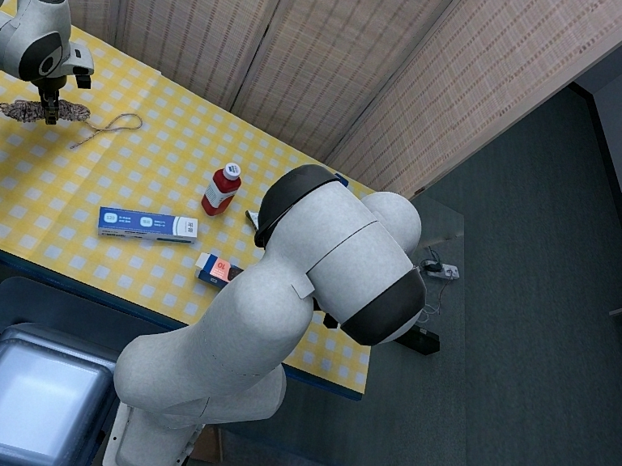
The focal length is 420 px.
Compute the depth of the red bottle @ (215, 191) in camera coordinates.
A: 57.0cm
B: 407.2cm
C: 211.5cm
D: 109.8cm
D: 109.8cm

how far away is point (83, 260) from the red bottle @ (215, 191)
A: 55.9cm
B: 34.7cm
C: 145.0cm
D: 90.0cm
B: 34.7cm

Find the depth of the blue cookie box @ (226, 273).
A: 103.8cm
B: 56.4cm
A: 103.8cm

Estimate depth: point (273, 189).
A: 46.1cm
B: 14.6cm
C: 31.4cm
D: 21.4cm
A: 46.1cm

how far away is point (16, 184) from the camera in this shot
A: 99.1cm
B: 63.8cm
A: 99.1cm

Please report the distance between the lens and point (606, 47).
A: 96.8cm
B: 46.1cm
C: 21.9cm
A: 96.8cm

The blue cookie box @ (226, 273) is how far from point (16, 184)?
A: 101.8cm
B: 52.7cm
B: 52.7cm

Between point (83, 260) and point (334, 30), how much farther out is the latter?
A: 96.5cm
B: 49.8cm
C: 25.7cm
B: 49.8cm

